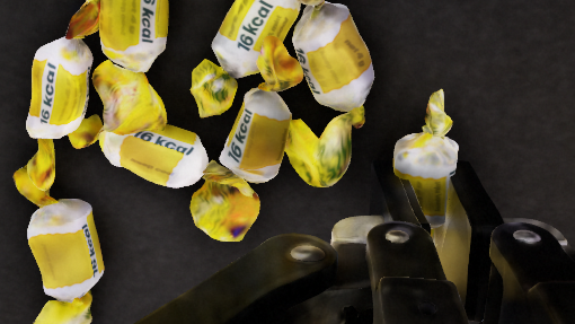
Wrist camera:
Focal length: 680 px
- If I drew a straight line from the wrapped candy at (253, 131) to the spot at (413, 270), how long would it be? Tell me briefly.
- roughly 6.1 cm
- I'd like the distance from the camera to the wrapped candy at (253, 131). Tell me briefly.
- It's about 16.2 cm away.
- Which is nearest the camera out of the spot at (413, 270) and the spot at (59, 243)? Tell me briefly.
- the spot at (413, 270)
